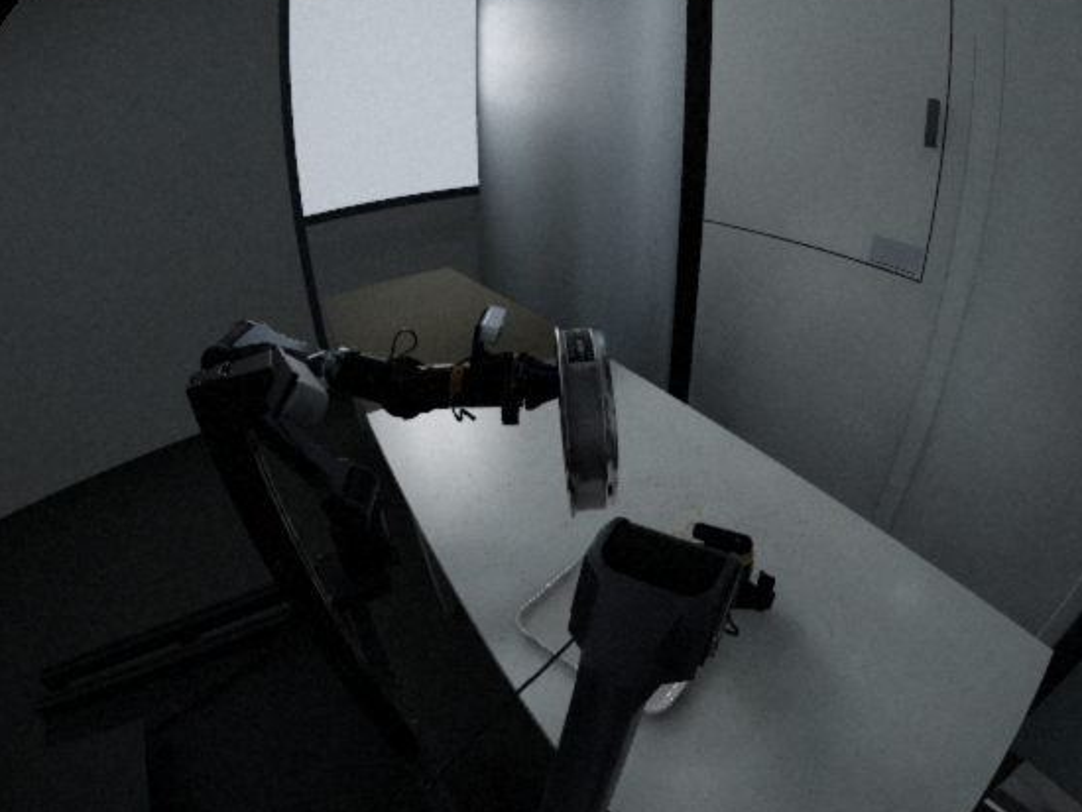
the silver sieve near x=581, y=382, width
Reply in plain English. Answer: Approximately 5.0 centimetres.
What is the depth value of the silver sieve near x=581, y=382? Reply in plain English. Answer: Close to 46.3 centimetres.
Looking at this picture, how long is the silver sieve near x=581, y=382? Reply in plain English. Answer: 18.3 centimetres, roughly.
